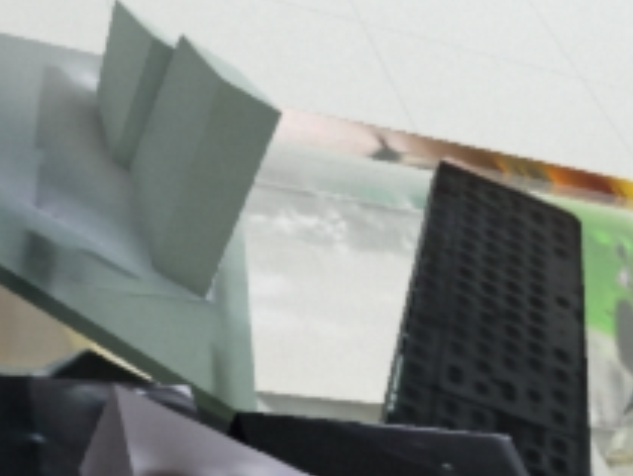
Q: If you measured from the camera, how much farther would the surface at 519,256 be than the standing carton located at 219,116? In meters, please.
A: 0.220 meters.
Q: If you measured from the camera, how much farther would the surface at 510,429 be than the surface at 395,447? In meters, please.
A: 0.269 meters.
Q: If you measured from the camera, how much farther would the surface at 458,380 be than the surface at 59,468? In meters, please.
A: 0.337 meters.
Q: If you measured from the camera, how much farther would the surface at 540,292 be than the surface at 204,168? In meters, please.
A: 0.176 meters.
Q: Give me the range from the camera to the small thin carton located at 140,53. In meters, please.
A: 0.902 meters.
